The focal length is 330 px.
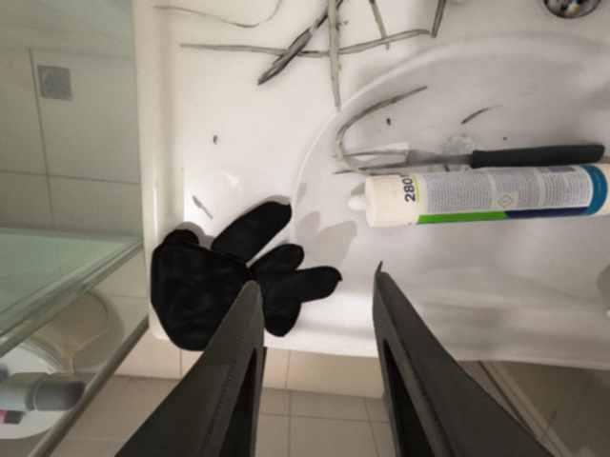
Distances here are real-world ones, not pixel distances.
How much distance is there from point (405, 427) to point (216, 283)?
0.197 metres

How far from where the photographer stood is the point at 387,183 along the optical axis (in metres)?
0.294

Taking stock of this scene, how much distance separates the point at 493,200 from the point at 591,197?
0.083 metres

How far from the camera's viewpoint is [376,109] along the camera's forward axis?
0.925ft

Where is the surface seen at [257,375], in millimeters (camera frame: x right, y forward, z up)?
(-14, 96, -43)

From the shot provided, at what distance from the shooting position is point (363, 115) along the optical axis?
28.2 cm

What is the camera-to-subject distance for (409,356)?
7.0cm

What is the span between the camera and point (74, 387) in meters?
0.230

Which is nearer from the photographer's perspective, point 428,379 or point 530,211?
point 428,379

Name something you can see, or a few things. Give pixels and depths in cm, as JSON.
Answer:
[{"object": "wide sealant strip", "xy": [335, 50], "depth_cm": 22.3}, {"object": "black glove", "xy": [197, 277], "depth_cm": 25.1}, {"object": "dark sealant strip", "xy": [271, 74], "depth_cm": 22.6}, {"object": "black handled carving fork", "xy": [523, 160], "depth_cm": 30.1}]

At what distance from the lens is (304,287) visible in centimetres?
27.1

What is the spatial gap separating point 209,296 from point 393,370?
0.196m

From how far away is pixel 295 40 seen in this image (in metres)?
0.220

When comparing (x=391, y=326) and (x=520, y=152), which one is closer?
(x=391, y=326)

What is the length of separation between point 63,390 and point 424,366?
0.853ft

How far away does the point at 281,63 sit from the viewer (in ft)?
0.734

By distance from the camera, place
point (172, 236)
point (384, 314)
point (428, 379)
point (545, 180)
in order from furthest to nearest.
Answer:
1. point (545, 180)
2. point (172, 236)
3. point (384, 314)
4. point (428, 379)

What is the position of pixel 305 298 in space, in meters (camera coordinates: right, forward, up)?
(0.000, 0.276, -0.059)
